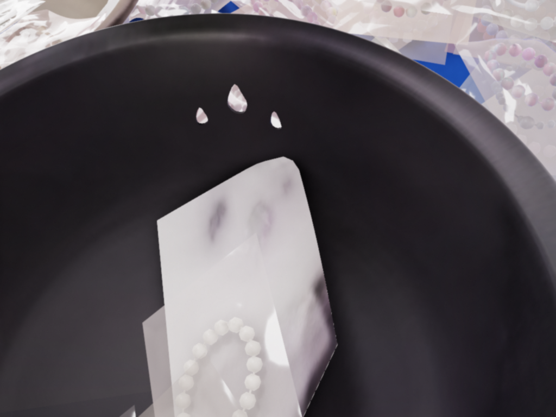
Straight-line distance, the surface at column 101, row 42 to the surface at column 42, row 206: 0.103 m.
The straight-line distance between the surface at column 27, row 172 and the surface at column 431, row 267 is 0.232 m.
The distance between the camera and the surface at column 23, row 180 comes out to 0.355 m.
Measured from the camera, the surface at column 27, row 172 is 0.355 m away.
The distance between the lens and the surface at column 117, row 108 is 0.360 m.
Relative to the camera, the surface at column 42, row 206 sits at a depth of 0.369 m.
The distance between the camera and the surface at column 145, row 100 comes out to 0.360 m.
